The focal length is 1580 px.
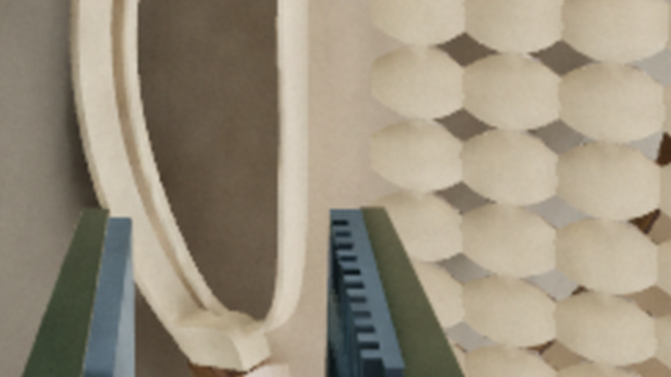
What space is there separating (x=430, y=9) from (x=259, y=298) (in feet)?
0.426

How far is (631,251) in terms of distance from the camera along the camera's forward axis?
0.817 feet

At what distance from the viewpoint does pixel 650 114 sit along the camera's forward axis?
0.791ft

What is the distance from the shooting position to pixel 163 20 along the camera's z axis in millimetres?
297

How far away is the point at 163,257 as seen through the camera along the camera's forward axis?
0.947 ft

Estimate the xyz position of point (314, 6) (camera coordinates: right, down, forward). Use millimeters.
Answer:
(-3, -30, 262)

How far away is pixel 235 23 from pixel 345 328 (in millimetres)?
150

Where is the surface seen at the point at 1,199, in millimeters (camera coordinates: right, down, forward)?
(-58, 2, 269)

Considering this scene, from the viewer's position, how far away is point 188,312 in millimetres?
289

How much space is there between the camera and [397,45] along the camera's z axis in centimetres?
25.8

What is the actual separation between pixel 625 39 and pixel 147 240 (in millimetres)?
96

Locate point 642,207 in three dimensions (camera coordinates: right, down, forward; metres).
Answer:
(0.047, 0.003, 0.246)

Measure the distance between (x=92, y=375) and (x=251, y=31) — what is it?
0.178 m

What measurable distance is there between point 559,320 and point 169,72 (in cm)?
9.3

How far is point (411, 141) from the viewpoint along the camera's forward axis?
0.854 feet

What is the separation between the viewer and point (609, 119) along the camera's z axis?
244mm

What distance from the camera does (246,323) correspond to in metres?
0.286

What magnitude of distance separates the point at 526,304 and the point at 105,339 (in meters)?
0.111
